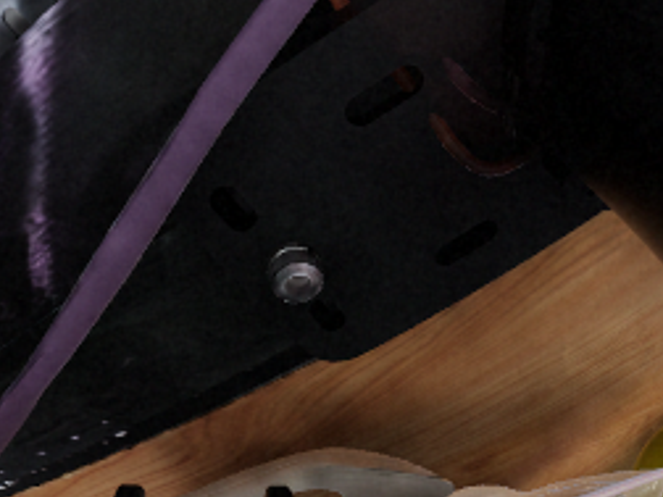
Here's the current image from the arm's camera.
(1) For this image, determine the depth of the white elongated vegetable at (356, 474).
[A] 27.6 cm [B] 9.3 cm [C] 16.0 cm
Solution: C
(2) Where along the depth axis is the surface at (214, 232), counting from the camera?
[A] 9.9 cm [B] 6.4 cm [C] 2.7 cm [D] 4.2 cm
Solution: A
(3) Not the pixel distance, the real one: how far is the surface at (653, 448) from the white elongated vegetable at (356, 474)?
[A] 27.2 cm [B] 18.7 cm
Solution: B
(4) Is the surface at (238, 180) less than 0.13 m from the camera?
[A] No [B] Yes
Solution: B
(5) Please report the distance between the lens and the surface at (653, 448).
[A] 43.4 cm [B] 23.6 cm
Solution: B
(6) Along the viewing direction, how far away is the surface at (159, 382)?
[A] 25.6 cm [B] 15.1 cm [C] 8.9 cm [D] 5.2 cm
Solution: B
